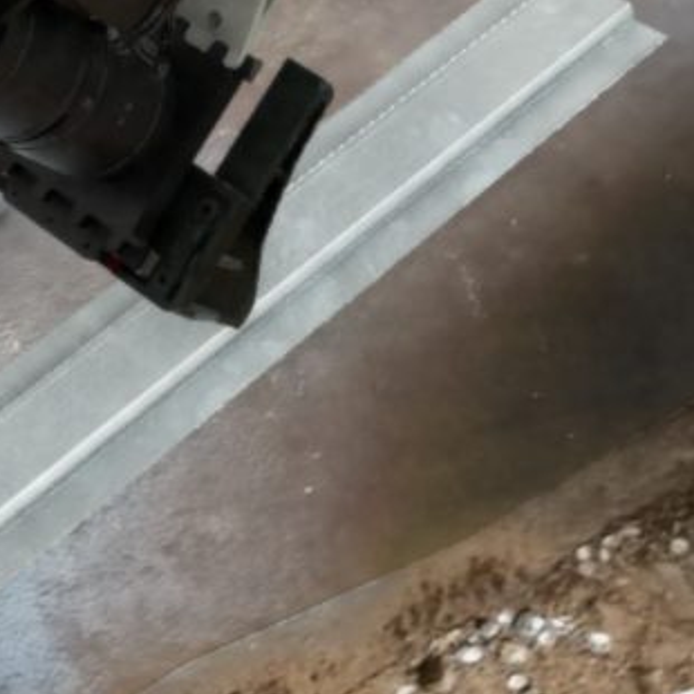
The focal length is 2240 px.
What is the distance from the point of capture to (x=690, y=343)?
36.73 inches

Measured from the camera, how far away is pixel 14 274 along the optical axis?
965mm

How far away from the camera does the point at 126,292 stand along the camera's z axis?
95.5cm

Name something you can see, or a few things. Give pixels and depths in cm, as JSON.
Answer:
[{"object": "silver metal strip", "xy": [79, 383], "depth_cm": 90.9}]

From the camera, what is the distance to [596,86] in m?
1.04

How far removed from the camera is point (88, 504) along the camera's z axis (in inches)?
34.51

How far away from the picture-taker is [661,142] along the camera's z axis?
1016 millimetres

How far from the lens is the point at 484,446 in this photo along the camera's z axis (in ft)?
2.94

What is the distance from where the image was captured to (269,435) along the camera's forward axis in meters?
0.90

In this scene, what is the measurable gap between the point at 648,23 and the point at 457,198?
0.15 metres

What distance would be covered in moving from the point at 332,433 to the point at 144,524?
87 mm

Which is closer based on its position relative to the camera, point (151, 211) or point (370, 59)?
point (151, 211)

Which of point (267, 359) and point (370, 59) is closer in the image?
point (267, 359)

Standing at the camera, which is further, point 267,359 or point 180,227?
point 267,359

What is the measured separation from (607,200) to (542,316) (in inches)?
3.02

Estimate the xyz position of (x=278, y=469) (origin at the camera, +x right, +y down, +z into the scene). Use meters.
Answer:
(-0.027, 0.049, 0.890)

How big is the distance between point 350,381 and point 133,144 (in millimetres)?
177

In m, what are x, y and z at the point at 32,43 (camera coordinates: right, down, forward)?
(-0.101, -0.097, 0.719)
